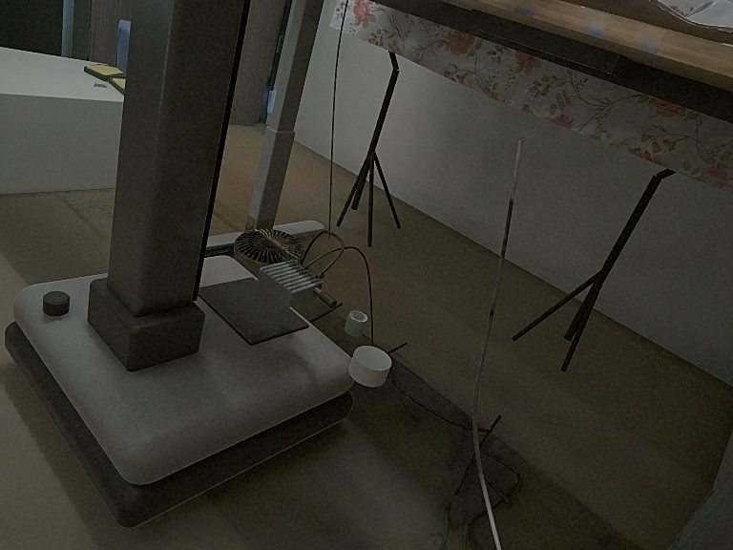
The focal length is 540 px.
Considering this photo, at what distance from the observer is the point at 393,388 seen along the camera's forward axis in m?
1.33

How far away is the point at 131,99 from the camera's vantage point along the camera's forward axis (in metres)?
0.74

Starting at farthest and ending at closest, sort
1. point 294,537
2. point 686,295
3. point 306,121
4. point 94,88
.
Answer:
point 306,121 > point 686,295 > point 94,88 > point 294,537

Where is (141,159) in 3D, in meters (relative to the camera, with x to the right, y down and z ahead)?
(-0.310, -0.159, 0.747)

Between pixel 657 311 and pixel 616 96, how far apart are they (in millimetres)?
991

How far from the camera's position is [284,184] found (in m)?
2.36

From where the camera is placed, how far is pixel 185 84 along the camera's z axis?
70.2 cm

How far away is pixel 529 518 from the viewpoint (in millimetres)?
1087

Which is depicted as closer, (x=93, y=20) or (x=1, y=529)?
(x=1, y=529)

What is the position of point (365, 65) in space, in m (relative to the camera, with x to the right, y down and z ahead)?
(-0.007, -1.024, 2.649)

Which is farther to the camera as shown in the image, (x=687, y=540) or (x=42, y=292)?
(x=687, y=540)

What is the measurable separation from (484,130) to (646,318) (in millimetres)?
996

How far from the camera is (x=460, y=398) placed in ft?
4.50

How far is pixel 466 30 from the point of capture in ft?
3.86

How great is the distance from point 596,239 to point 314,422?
152.9 centimetres

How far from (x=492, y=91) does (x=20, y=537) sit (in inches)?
57.81

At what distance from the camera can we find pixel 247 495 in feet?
3.10

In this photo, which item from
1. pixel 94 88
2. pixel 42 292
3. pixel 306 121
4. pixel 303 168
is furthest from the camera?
pixel 306 121

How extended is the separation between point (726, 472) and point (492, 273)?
1.04 metres

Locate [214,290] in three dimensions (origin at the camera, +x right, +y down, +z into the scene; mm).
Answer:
(-313, 32, 1114)

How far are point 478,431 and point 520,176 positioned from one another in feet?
4.30

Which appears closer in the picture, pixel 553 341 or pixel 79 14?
pixel 553 341

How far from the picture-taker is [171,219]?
2.600 feet
